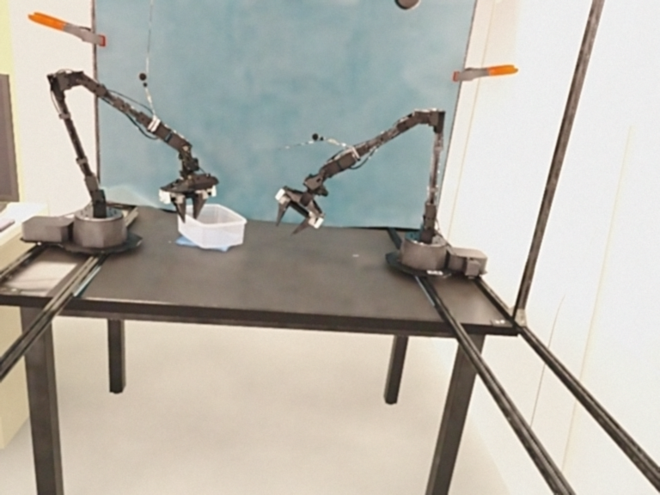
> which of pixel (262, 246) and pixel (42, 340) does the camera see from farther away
Pixel (262, 246)
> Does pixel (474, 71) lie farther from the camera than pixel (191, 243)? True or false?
True
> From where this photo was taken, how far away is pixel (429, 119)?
1.35 meters
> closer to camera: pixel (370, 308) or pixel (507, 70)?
Pixel (370, 308)
